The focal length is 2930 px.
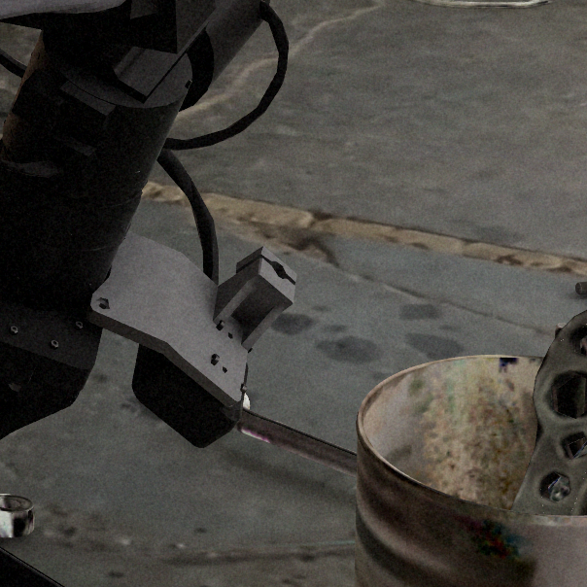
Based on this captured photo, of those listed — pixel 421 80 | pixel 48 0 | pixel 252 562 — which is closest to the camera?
pixel 48 0

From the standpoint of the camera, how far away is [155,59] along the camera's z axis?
105.2cm

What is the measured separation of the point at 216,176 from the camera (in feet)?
5.18

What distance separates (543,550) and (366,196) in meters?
0.67

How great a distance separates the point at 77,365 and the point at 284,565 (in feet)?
0.49

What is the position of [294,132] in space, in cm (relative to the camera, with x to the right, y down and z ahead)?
(0.1, -9.1, 164.9)

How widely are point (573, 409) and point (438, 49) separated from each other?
2.688 ft

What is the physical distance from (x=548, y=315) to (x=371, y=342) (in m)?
0.10

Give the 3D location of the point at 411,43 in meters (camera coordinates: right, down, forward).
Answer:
(0.073, -0.154, 1.807)

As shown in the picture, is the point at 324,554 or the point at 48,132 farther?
the point at 324,554

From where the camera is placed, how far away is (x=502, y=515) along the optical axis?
90.7 cm

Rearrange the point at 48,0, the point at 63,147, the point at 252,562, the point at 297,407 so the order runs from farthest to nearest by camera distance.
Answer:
the point at 297,407 → the point at 252,562 → the point at 63,147 → the point at 48,0

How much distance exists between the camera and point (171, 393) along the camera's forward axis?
1.11 meters

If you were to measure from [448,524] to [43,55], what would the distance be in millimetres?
242

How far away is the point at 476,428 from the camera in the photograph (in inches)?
40.21

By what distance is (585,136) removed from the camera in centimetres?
167.1

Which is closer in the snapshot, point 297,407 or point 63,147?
point 63,147

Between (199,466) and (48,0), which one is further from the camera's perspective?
(199,466)

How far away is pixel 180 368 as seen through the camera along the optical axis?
3.630 ft

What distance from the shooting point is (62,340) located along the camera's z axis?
1093mm

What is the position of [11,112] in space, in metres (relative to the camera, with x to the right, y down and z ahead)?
(-0.103, -0.066, 1.070)

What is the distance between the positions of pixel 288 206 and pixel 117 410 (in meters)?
0.27

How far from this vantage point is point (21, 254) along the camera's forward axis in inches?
42.62
